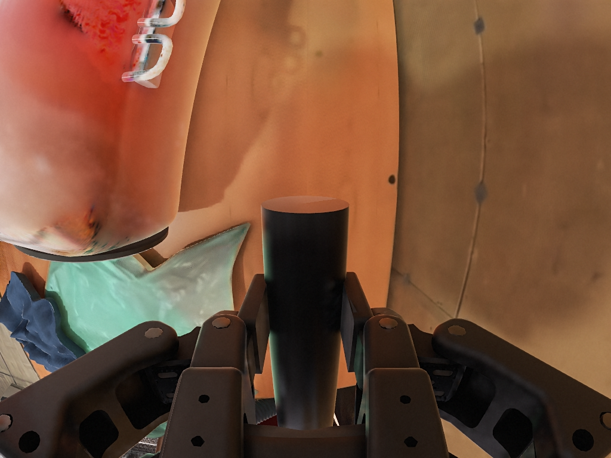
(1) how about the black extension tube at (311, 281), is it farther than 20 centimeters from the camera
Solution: No
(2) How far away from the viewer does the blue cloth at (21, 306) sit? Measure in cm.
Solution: 21.5 centimeters from the camera.
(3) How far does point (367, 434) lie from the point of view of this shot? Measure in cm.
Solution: Roughly 3.4 centimeters.
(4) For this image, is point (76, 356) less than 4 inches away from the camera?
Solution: No
